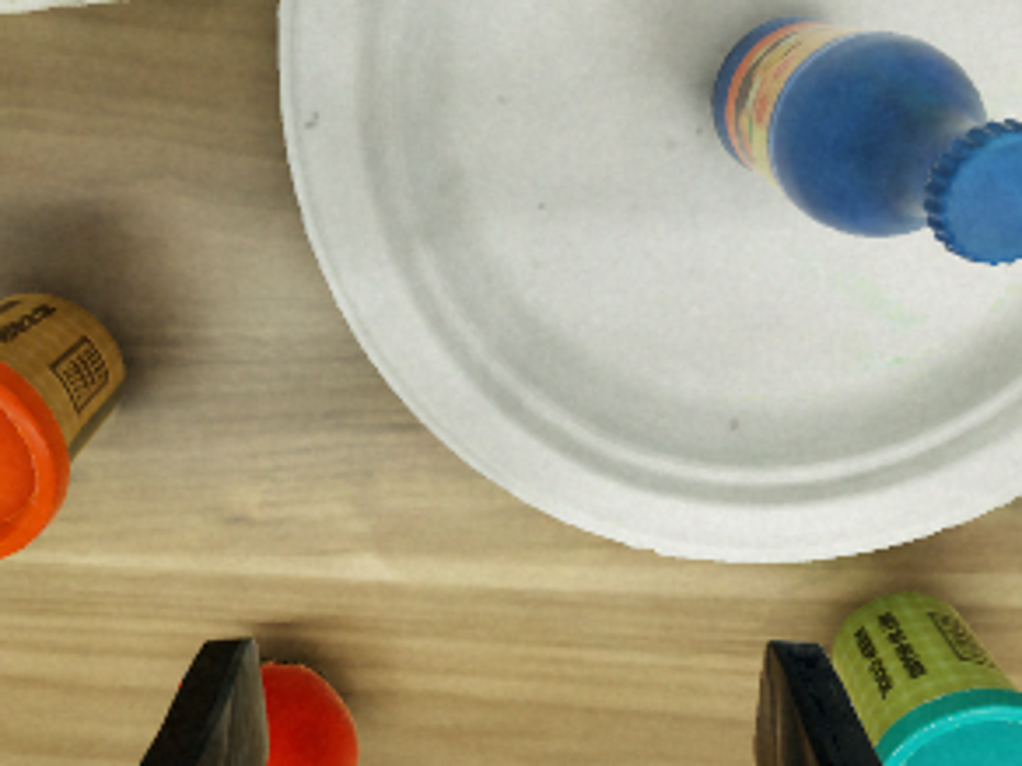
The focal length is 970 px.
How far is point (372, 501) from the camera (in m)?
0.27
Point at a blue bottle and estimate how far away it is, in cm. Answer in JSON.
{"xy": [845, 99], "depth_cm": 14.8}
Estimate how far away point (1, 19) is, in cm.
21.5
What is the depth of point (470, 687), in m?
0.29
